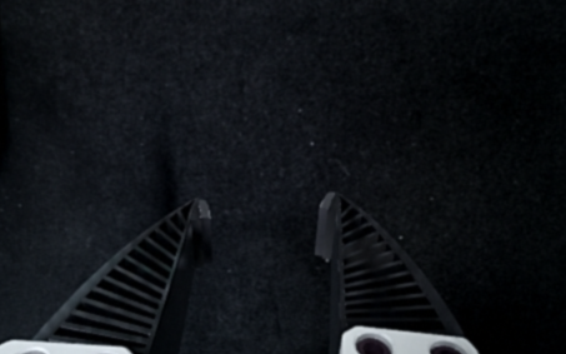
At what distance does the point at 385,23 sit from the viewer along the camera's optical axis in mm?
201

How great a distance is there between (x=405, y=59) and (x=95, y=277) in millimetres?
162

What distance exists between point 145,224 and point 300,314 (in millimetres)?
84

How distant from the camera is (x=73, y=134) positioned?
196 millimetres

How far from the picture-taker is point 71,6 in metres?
0.188

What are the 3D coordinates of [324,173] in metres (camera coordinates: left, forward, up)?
(-0.018, 0.209, 0.001)

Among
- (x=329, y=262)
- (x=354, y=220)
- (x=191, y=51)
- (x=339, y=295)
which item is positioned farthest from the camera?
(x=329, y=262)

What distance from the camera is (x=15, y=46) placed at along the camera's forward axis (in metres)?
0.188

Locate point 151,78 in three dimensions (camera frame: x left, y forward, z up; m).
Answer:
(0.056, 0.195, 0.042)

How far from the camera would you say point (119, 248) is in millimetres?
206

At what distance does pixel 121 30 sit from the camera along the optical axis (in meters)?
0.191

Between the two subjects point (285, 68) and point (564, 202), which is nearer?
point (285, 68)

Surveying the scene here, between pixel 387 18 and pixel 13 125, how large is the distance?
16.6 centimetres

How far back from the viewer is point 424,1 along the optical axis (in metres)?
0.201

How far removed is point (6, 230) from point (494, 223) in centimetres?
22.2

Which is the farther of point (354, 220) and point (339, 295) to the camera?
point (354, 220)

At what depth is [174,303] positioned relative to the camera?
86 millimetres

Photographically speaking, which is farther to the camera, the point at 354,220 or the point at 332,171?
the point at 332,171

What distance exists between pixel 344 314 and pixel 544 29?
0.181 meters

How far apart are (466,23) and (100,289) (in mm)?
183

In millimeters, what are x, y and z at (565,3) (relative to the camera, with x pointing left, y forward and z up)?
(-113, 206, 70)

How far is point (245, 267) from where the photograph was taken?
213 mm

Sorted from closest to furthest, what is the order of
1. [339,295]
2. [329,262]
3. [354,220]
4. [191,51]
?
[339,295] < [354,220] < [191,51] < [329,262]
